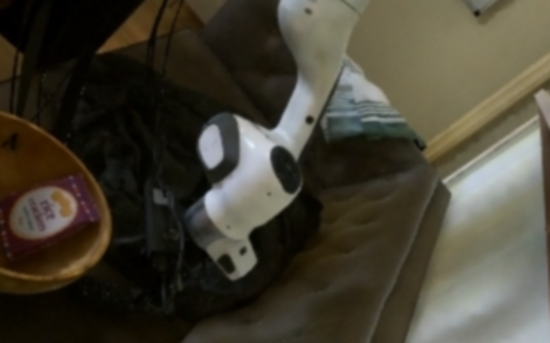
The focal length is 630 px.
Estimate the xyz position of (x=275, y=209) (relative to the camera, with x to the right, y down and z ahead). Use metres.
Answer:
(0.002, 0.054, 0.889)

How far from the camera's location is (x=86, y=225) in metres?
0.98

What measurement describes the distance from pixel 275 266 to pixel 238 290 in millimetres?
110

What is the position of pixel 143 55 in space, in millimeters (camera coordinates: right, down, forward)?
(-310, -270, 1545)

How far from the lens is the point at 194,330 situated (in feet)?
3.72

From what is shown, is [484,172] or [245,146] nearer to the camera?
[245,146]

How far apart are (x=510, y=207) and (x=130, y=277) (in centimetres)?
82.5

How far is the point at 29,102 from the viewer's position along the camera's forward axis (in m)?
1.19

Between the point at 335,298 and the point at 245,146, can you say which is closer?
the point at 245,146

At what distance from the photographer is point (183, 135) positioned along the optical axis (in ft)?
4.28

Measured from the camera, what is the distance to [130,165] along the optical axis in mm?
1166

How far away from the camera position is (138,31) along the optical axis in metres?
2.57

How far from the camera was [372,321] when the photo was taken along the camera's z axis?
1.02 meters

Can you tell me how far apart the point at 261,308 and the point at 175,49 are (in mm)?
782

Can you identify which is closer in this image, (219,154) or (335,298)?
(219,154)

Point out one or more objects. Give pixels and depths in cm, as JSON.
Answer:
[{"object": "packet", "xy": [39, 206], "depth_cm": 95.3}]

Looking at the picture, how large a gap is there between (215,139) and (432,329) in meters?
0.52

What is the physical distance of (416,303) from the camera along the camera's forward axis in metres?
1.26
